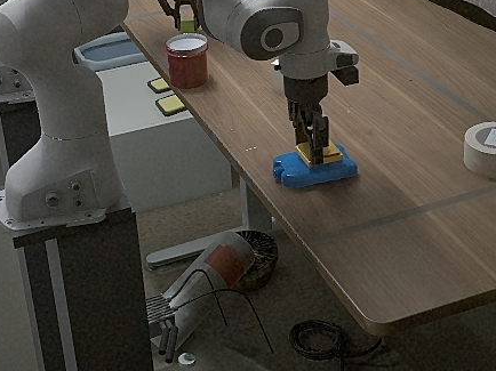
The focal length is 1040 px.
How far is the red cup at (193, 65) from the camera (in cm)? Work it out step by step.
Physical size ≈ 8.1 cm
Edges: (169, 67), (207, 65)
Size in pixels = √((207 - 169)² + (67 - 65)²) = 38 px
Depth = focal length · physical size / size in pixels = 1040 · 8.1 / 38 = 221.7 cm
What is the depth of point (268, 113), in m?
2.059
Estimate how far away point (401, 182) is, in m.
1.798
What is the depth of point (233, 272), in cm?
280.8
